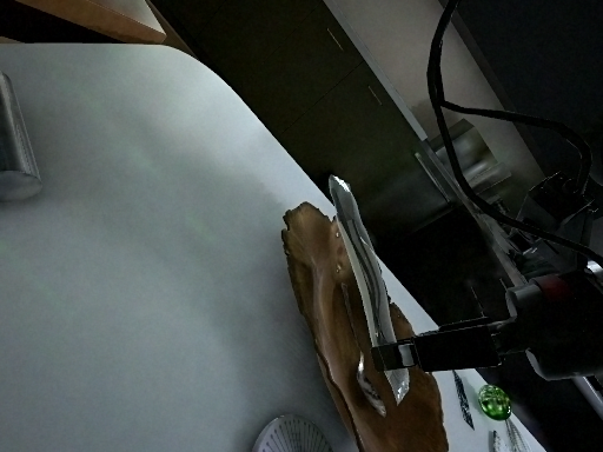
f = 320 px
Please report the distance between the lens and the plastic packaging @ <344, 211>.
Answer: about 34.4 cm
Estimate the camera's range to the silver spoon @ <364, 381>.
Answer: about 36.8 cm
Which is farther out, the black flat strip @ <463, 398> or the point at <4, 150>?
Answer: the black flat strip @ <463, 398>
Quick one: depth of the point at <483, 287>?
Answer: about 192.8 cm
